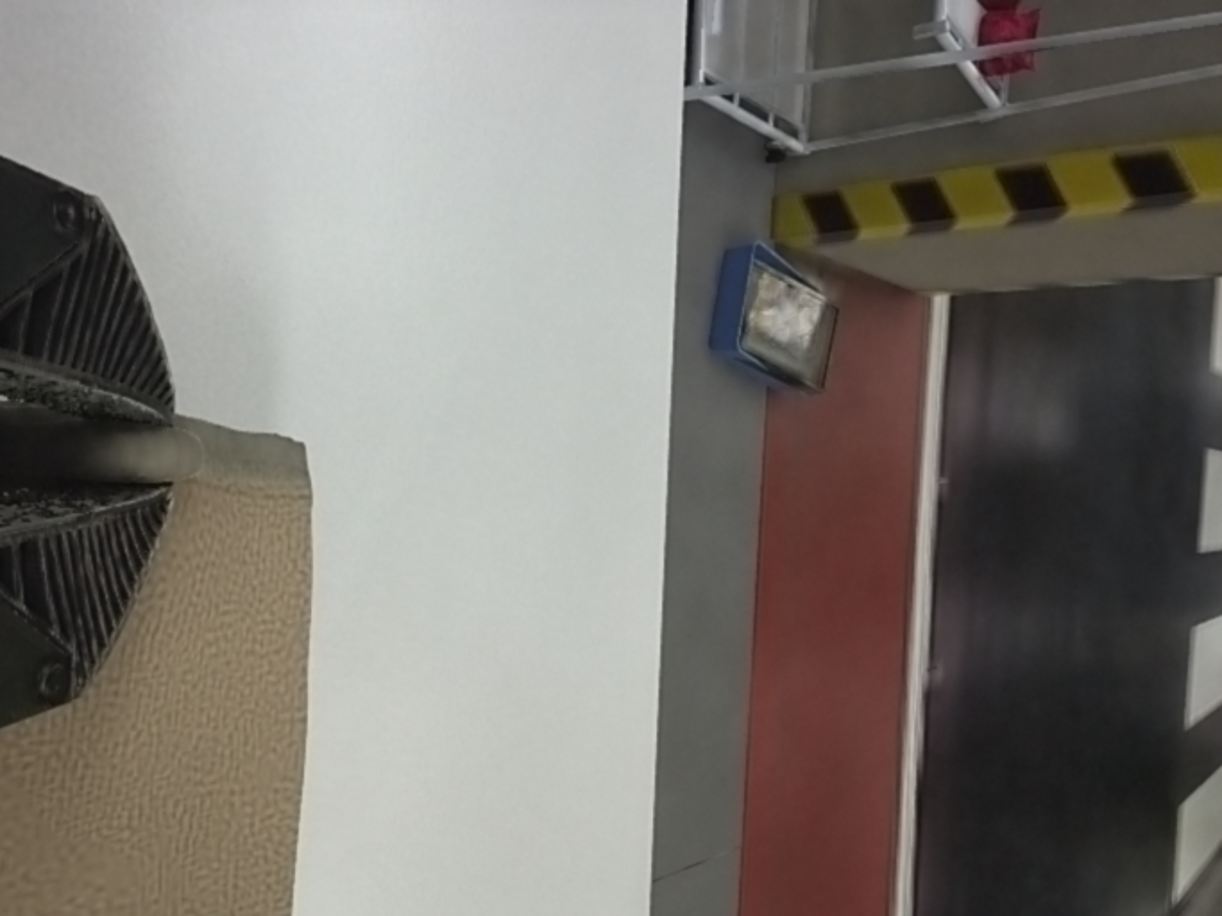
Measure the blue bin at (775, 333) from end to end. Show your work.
Actual span ≈ 23.2 cm
Endpoints: (762, 382), (786, 263)
Apparent span = √((786 − 762)² + (382 − 263)²) = 121 px
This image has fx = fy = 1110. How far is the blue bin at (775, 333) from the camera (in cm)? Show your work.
Depth = focal length × actual span ÷ apparent span = 1110 × 23.2 ÷ 121 = 212.8 cm
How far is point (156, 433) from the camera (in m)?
0.190
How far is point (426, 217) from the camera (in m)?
0.435
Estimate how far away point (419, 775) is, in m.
0.452
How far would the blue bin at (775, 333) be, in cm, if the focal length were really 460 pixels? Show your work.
Depth = focal length × actual span ÷ apparent span = 460 × 23.2 ÷ 121 = 88.2 cm
